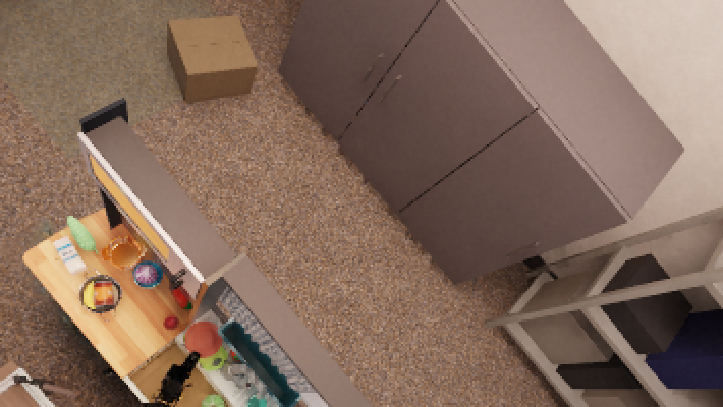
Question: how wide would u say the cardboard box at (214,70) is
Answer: roughly 0.35 meters

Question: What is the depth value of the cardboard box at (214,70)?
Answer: roughly 1.81 meters

